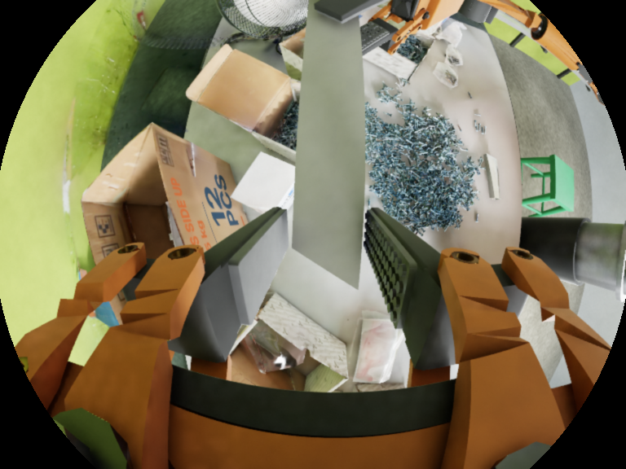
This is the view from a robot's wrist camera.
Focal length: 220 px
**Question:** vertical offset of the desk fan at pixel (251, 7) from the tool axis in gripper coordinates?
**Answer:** 344 millimetres up

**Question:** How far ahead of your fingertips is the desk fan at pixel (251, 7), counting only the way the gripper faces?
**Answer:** 229 millimetres

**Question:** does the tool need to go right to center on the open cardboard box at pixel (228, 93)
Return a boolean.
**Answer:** False

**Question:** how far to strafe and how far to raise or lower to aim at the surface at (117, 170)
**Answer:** 313 millimetres to the left, 52 millimetres up

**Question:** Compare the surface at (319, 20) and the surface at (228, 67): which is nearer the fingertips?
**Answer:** The surface at (319, 20)

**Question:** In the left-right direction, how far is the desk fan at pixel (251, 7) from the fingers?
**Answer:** 133 millimetres to the left

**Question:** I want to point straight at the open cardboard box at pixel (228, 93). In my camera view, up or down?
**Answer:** Up

